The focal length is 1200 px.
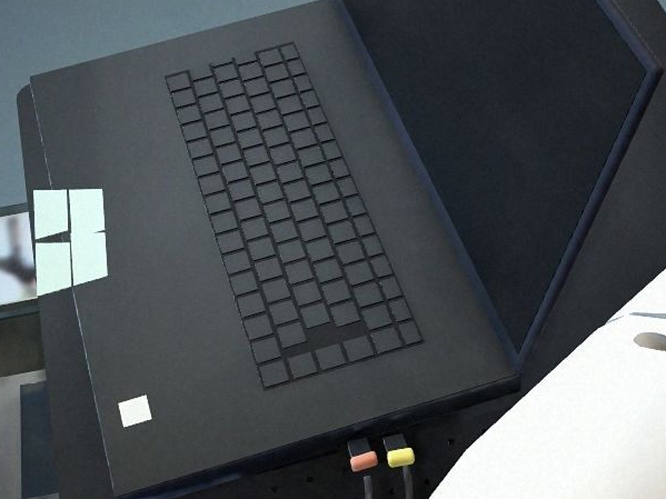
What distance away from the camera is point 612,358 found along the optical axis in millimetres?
356

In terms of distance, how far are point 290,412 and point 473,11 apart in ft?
0.896

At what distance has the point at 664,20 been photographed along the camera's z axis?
1107 mm

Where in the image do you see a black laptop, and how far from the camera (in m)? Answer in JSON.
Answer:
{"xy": [322, 170], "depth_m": 0.867}

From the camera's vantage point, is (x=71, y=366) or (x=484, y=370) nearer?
(x=484, y=370)

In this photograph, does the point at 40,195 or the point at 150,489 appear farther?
the point at 40,195

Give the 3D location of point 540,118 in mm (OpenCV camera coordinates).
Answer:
(117, -74, 681)

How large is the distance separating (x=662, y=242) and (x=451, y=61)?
26.7cm

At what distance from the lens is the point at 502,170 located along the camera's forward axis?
733 millimetres

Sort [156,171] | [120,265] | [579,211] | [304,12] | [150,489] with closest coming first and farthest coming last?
[579,211] < [150,489] < [120,265] < [156,171] < [304,12]

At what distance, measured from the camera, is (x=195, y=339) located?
0.782 metres

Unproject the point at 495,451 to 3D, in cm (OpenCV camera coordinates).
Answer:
(4.6, 5.8, 34.5)

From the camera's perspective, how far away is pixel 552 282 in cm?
69.0

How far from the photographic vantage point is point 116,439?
0.738 meters

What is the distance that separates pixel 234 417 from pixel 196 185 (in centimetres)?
20.1

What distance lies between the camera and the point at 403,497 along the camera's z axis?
31.90 inches

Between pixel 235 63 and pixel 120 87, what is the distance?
9.2 centimetres

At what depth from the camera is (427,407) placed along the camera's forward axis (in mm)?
742
